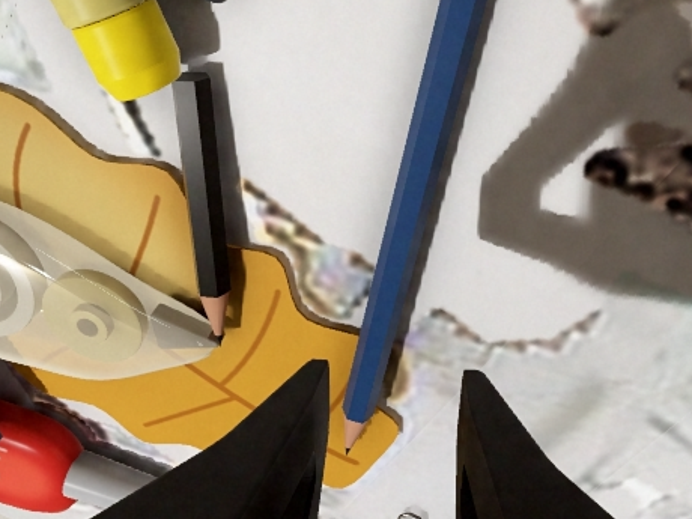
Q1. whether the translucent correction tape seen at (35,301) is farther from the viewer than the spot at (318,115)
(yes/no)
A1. Yes

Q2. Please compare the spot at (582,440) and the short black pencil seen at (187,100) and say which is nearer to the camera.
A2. short black pencil seen at (187,100)

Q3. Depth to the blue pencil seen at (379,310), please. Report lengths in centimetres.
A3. 15.8

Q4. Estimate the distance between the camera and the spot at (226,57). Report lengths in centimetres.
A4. 14.5

